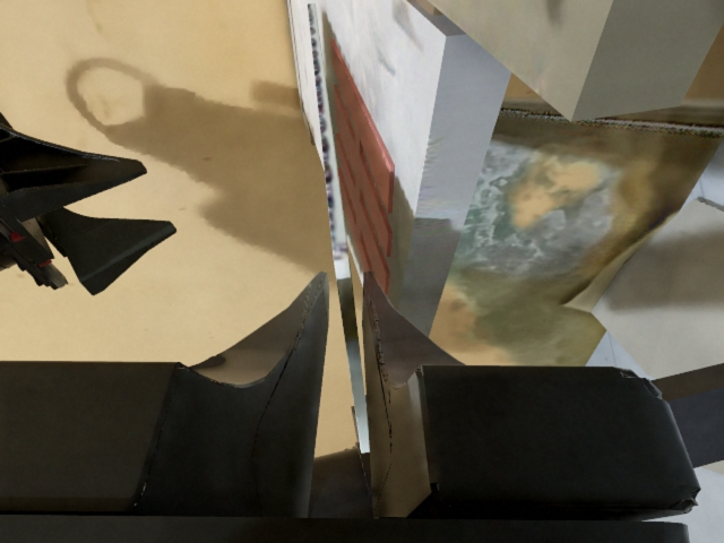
Operator: The white board near (336, 200) — depth? I need it in centimetres. Answer in a sentence.
Robot: Relative to the camera, the white board near (336, 200) sits at a depth of 14.1 cm.
Operator: Could you work out the distance between the white board near (336, 200) and point (668, 352)? I need it in centimetres. Answer in a sentence.
Robot: The white board near (336, 200) and point (668, 352) are 92.9 cm apart.
Operator: Given 20 cm, is point (391, 100) nearer the camera than that?
Robot: yes
Operator: Tell me the distance between point (654, 248) and point (391, 100). I need it in centimetres. Answer in a sentence.
Robot: The direct distance between point (654, 248) and point (391, 100) works out to 84.0 cm.
Operator: Camera distance of point (408, 92)? I need it in centimetres. Answer in a sentence.
Robot: The estimated depth of point (408, 92) from the camera is 12.9 cm.
Operator: How far is point (385, 316) from me, looking through this camera? I need it in centimetres. Answer in a sentence.
Robot: In camera coordinates, point (385, 316) has a depth of 10.5 cm.
Operator: hey which is further back, point (654, 248) or point (210, 532)
Answer in a sentence.
Robot: As for point (654, 248) and point (210, 532), the farther away is point (654, 248).
